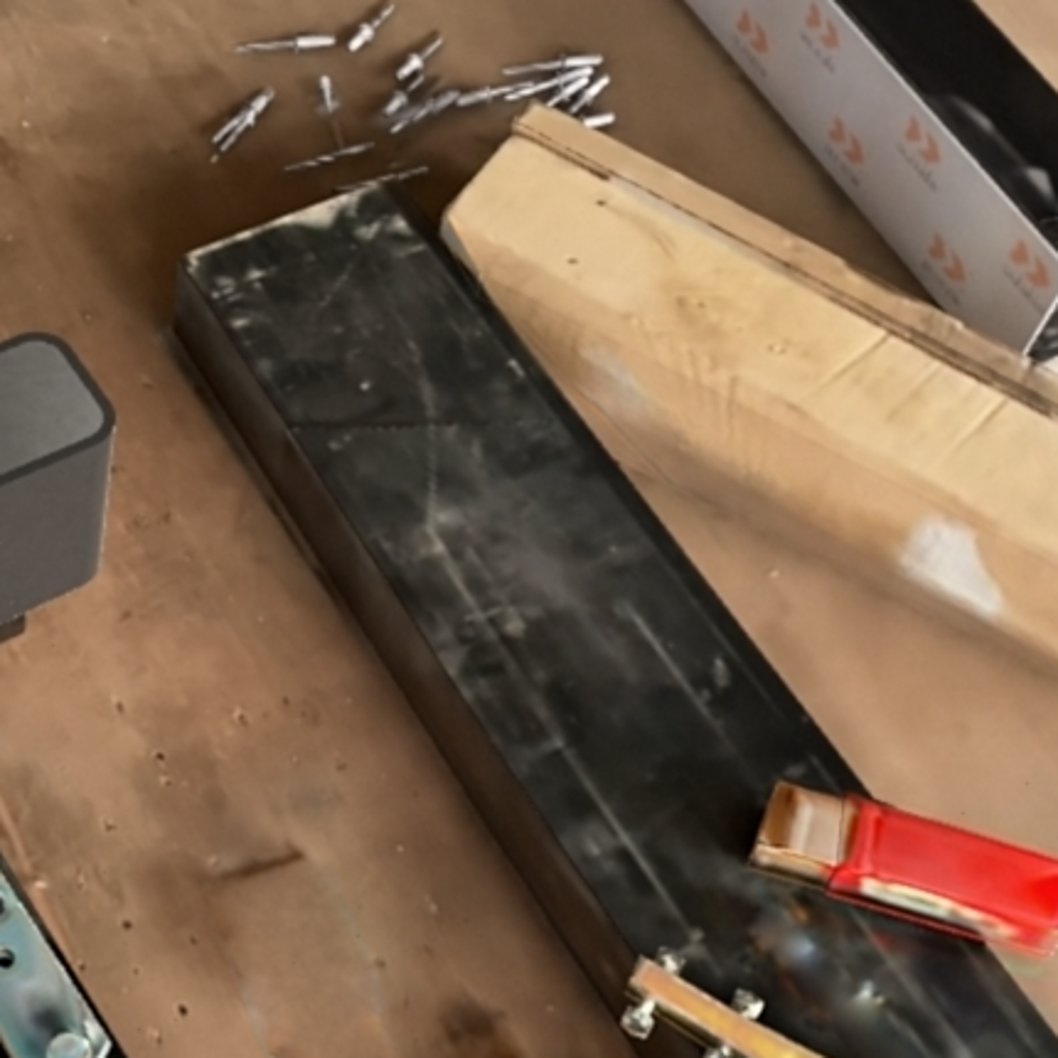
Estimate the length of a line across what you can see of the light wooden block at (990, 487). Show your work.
Actual span: about 10.5 cm
Edges: (925, 612), (1053, 369)
Apparent span = sqrt((1053 - 925)^2 + (612 - 369)^2) = 275 px
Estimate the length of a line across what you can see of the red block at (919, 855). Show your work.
Actual span: about 3.3 cm
Edges: (901, 915), (932, 817)
Apparent span = sqrt((932 - 901)^2 + (915 - 817)^2) = 103 px
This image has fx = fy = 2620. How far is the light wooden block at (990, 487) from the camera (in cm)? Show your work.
Distance from the camera = focal length * actual span / apparent span = 2620 * 10.5 / 275 = 100.0 cm
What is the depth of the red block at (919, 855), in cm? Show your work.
Distance from the camera = focal length * actual span / apparent span = 2620 * 3.3 / 103 = 83.9 cm
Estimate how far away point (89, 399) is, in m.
0.750
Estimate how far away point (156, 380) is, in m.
1.026
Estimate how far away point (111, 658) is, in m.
0.945
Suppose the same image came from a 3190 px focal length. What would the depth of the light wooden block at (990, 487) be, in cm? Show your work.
Distance from the camera = focal length * actual span / apparent span = 3190 * 10.5 / 275 = 121.8 cm
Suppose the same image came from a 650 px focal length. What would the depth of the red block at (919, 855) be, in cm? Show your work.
Distance from the camera = focal length * actual span / apparent span = 650 * 3.3 / 103 = 20.8 cm
